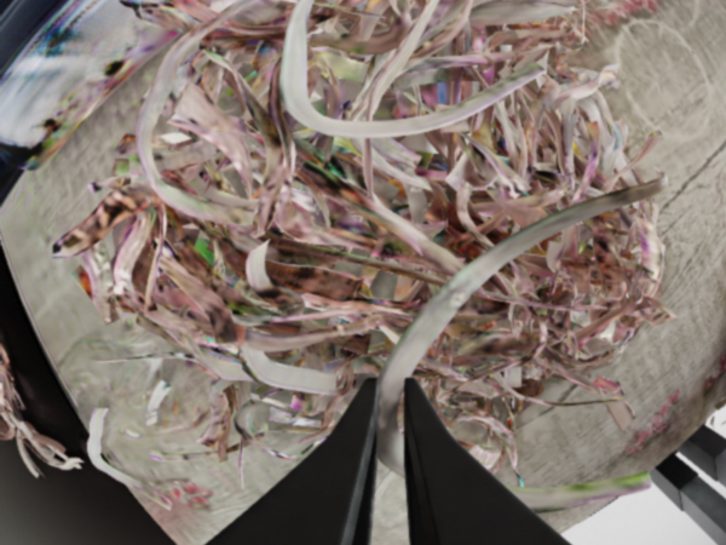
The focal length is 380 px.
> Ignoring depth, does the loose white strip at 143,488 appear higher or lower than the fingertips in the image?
lower
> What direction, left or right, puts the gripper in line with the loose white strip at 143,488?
left
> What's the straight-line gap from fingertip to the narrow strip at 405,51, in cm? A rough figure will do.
12 centimetres
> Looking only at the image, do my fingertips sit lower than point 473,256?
yes
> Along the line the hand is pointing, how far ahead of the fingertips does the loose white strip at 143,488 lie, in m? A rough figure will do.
0.07 metres
